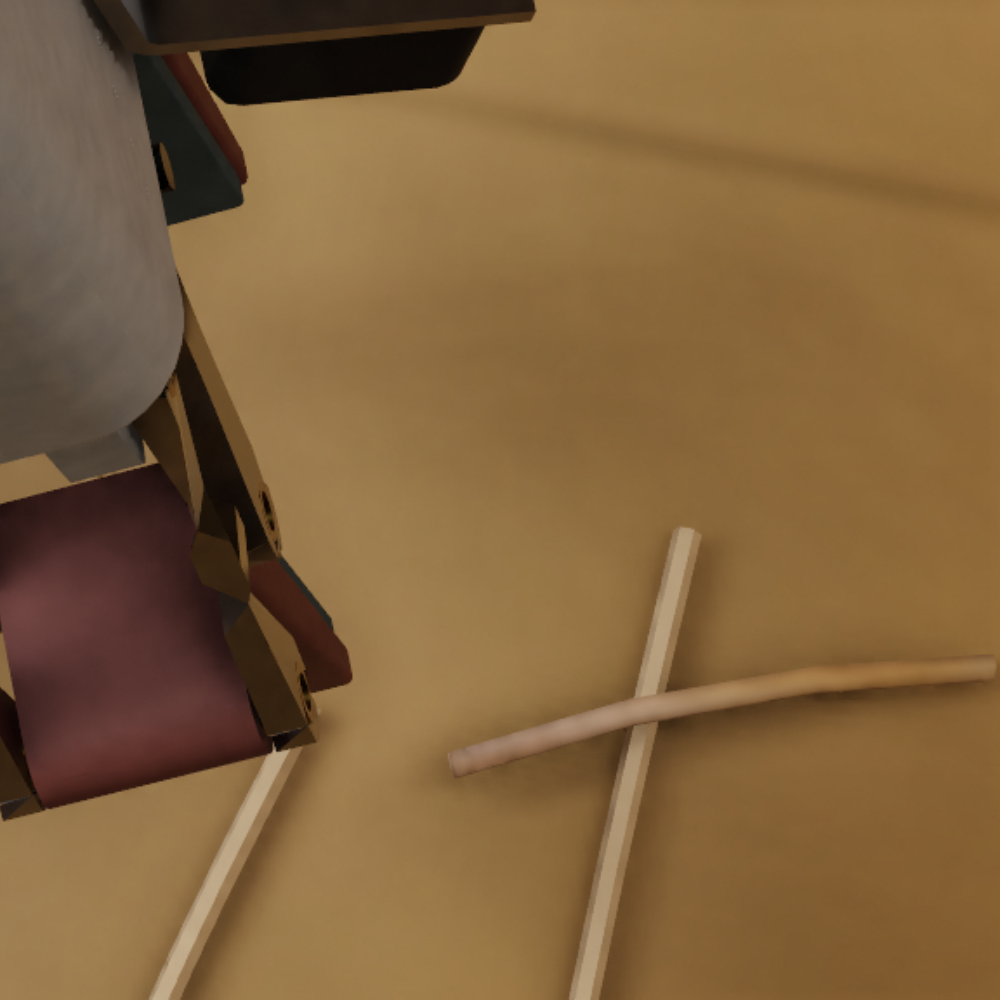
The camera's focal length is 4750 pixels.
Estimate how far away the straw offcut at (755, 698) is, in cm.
56.4
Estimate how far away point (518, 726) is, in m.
0.558
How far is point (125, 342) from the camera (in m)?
0.393
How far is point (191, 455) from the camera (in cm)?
43.0
